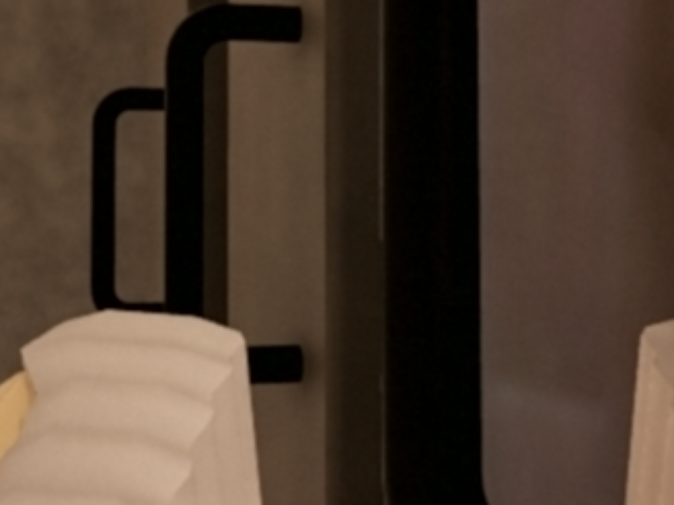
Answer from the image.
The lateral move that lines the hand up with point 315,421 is 33 millimetres left.
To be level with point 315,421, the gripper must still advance 172 millimetres.
